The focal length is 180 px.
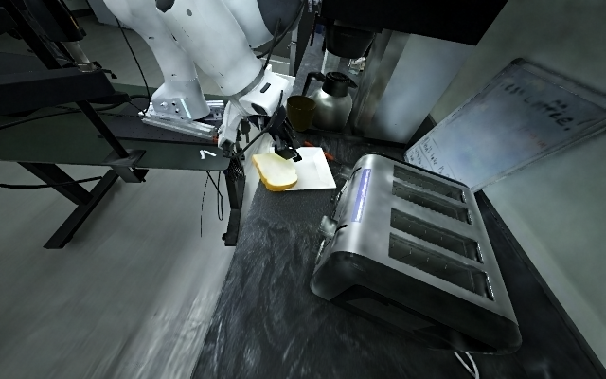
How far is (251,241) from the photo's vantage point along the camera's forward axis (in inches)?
16.06

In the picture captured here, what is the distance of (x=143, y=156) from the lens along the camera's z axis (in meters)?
0.657

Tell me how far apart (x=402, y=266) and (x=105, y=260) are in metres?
1.593

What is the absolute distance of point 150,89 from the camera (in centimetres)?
95.8

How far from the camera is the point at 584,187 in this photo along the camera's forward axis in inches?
12.52

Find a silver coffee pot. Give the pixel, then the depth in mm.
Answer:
(334, 94), 637 mm

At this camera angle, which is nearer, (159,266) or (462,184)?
(462,184)

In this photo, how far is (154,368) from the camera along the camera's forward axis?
839 millimetres

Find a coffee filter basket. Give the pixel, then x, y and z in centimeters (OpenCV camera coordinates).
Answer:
(347,46), at (12.7, -41.1, 51.6)

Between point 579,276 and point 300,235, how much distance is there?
1.632 ft

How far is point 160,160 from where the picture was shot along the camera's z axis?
658 mm

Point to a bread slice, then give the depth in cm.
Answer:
[282,175], 49.5 cm

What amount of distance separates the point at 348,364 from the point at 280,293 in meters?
0.160

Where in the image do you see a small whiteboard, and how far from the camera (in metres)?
(489, 153), 0.440 metres

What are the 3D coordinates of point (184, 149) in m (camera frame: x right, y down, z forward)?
(-0.474, -0.160, 0.714)

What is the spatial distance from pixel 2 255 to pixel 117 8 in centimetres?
158.8

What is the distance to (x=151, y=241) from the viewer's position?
117.7cm

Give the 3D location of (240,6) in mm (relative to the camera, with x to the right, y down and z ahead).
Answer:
(-94, -274, 268)

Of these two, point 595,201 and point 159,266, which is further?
point 159,266

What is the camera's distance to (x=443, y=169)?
0.535 metres

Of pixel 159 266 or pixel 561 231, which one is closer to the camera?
pixel 561 231
